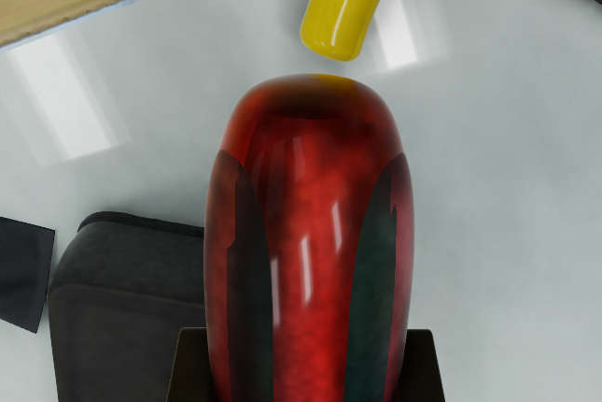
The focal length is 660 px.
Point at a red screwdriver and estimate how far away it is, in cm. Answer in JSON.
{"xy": [332, 236], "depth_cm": 8.9}
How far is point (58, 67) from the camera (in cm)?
16.0
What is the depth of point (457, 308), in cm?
18.4
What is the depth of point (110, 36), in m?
0.155
